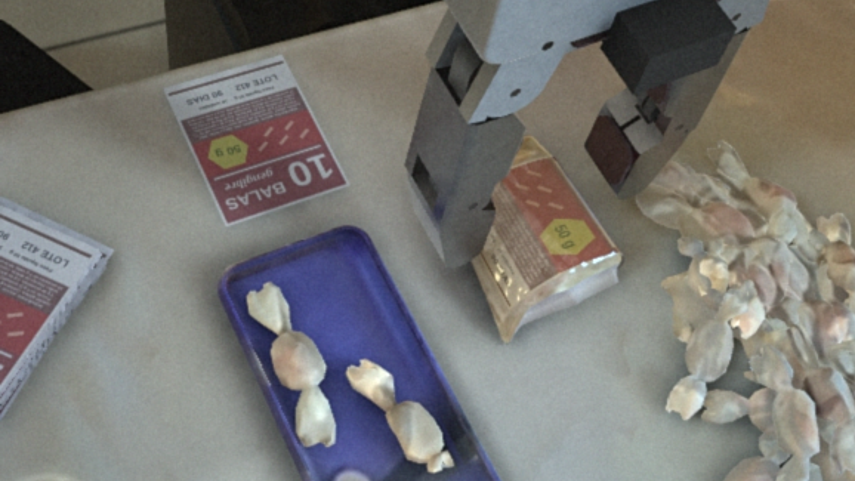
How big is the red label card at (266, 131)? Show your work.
Physical size ≈ 6.7 cm
Endpoints: (196, 164), (312, 111)
Size in pixels = √((312 - 196)² + (164 - 111)²) = 128 px
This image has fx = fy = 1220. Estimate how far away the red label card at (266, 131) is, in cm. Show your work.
Depth = focal length × physical size / size in pixels = 1220 × 6.7 / 128 = 63.9 cm
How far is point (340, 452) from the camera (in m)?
0.547
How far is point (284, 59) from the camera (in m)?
0.663
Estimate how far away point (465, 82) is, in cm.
46.3
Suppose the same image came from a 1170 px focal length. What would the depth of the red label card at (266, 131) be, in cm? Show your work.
Depth = focal length × physical size / size in pixels = 1170 × 6.7 / 128 = 61.2 cm
